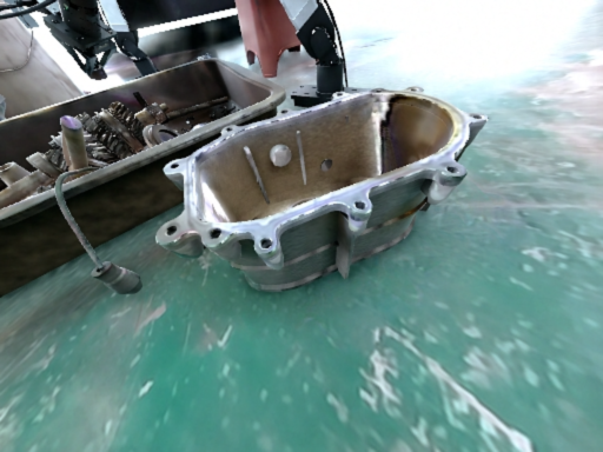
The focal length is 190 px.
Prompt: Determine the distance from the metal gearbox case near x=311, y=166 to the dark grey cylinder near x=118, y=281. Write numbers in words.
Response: two hundred fifty-five millimetres

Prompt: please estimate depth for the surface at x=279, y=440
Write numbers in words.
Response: one hundred fifty-two millimetres

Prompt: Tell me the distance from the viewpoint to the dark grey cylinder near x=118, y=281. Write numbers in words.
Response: one hundred ninety-six millimetres

